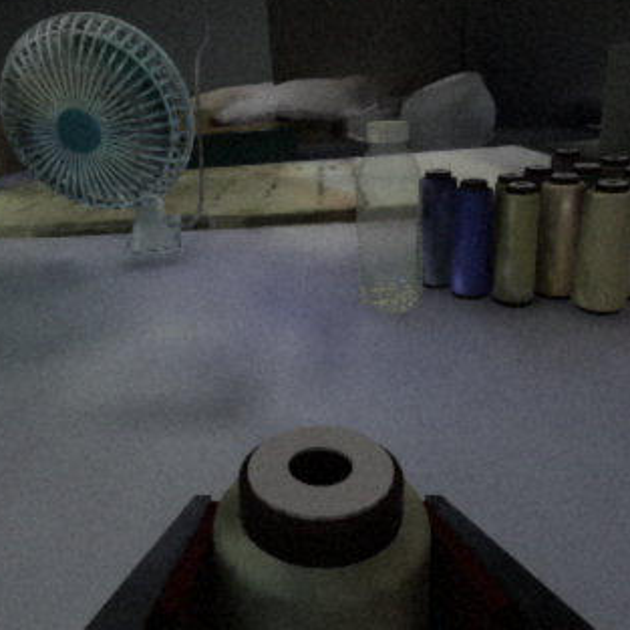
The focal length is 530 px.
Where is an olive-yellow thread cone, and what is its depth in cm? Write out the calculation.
Position in the image: (616, 216)
Endpoints: (597, 315), (611, 179)
Apparent size = sqrt((611 - 597)^2 + (315 - 179)^2) = 137 px
Actual size: about 12.7 cm
Distance = focal length * actual size / apparent size = 530 * 12.7 / 137 = 49.1 cm
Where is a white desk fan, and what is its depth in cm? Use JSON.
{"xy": [93, 111], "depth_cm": 58.6}
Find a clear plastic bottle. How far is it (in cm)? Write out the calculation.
Position in the image: (391, 280)
Endpoints: (388, 142), (388, 313)
Apparent size = 313 - 142 = 171 px
Actual size: about 16.7 cm
Distance = focal length * actual size / apparent size = 530 * 16.7 / 171 = 51.8 cm
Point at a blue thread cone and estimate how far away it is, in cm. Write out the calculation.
Position in the image: (476, 258)
Endpoints: (469, 299), (473, 179)
Apparent size = sqrt((473 - 469)^2 + (299 - 179)^2) = 120 px
Actual size: about 12.4 cm
Distance = focal length * actual size / apparent size = 530 * 12.4 / 120 = 54.8 cm
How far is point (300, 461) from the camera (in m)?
0.091
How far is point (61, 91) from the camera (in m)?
0.579
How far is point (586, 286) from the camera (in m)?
0.495
